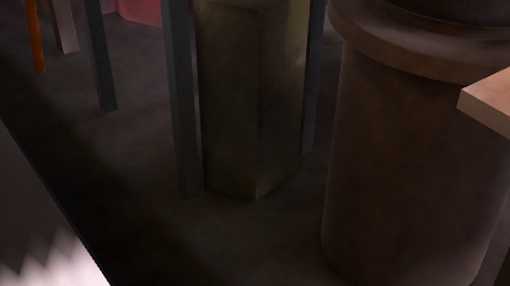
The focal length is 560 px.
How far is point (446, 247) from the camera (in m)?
0.860
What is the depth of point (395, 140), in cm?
75.5
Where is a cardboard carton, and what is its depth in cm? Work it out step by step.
Position in the image: (239, 128)
Edges: (197, 83), (303, 91)
Size in pixels = sqrt((303 - 197)**2 + (91 - 83)**2) = 106 px
Actual size ~ 19.8 cm
Depth = focal length * actual size / size in pixels = 560 * 19.8 / 106 = 104.6 cm
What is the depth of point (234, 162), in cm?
106.5
